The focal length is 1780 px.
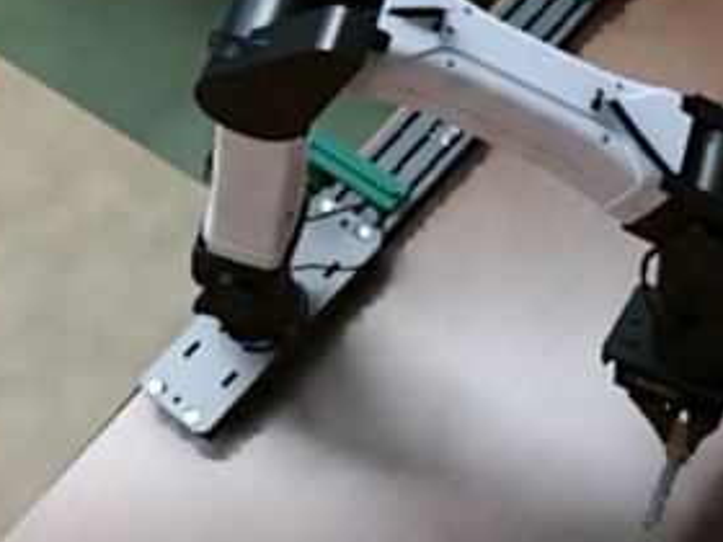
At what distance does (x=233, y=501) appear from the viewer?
4.126ft

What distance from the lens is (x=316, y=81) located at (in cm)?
89.9

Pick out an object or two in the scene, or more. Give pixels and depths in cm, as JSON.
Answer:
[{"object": "wooden block peg", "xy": [675, 460], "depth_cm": 114.8}]

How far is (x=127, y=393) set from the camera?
53.52 inches

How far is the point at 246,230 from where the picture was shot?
3.698 ft

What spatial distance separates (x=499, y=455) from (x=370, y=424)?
9.7cm

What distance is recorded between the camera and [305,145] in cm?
104.2

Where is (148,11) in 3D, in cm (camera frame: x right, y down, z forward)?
(-29.7, -36.2, 247.6)

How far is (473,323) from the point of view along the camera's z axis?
1286 millimetres

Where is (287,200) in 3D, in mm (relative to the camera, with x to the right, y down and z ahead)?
(-45, -43, 1087)

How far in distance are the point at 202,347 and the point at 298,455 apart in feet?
0.352

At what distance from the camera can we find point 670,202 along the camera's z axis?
3.047ft

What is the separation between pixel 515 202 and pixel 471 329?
0.358 feet

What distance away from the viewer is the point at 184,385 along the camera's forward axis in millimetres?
1281

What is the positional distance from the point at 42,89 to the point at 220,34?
2.051 ft
